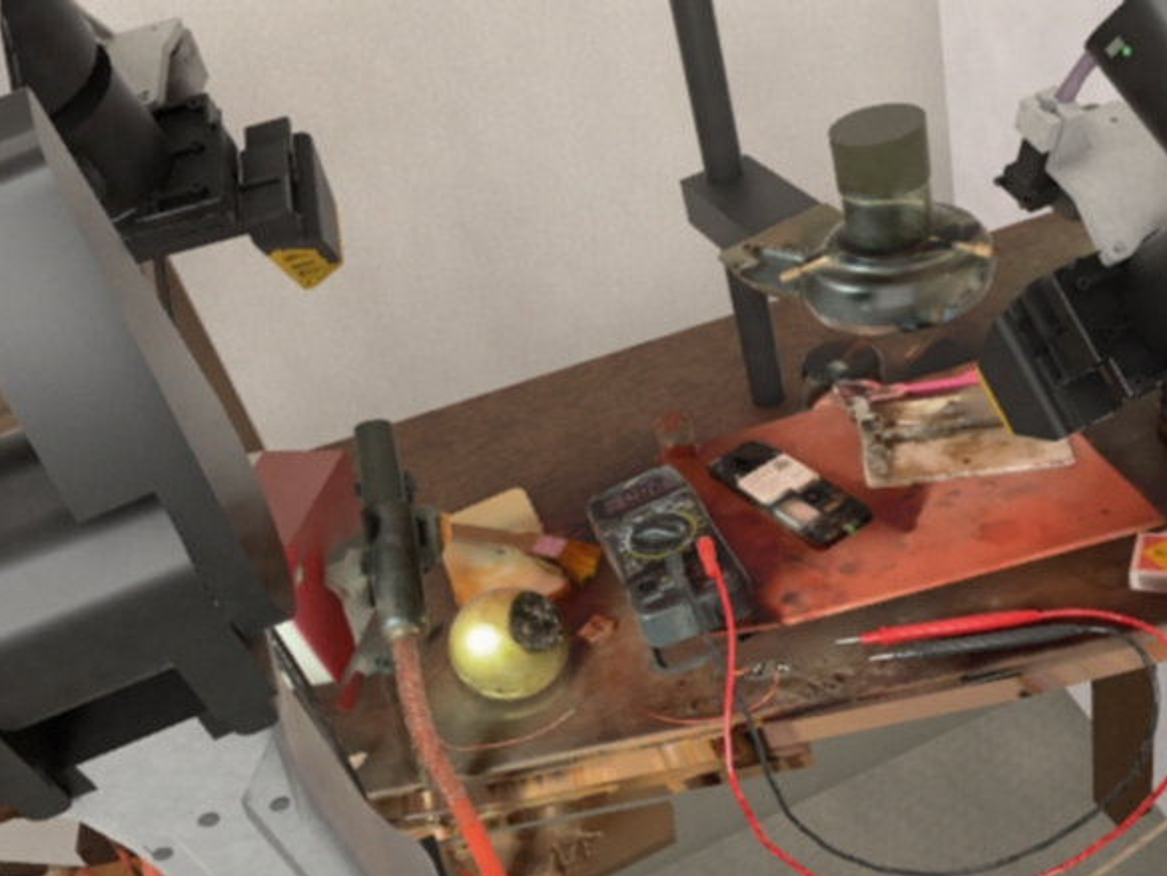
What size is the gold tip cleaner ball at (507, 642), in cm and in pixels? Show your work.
Actual size ≈ 7.1 cm
Endpoints: (448, 642), (568, 642)
Size in the image = 568 - 448 = 120 px
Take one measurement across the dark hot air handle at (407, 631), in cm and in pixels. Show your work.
Actual size ≈ 22.7 cm
Endpoints: (369, 421), (439, 800)
Size in the image = sqrt((439 - 369)^2 + (800 - 421)^2) = 385 px
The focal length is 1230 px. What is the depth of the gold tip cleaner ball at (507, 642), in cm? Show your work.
Distance = focal length * actual size / size in the image = 1230 * 7.1 / 120 = 72.8 cm
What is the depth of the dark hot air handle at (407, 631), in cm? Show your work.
Distance = focal length * actual size / size in the image = 1230 * 22.7 / 385 = 72.5 cm
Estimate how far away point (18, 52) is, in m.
0.416
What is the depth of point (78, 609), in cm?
24.7
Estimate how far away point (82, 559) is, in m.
0.245
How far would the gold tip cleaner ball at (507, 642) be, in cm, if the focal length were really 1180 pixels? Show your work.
Distance = focal length * actual size / size in the image = 1180 * 7.1 / 120 = 69.8 cm
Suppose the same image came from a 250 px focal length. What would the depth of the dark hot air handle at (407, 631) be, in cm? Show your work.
Distance = focal length * actual size / size in the image = 250 * 22.7 / 385 = 14.7 cm
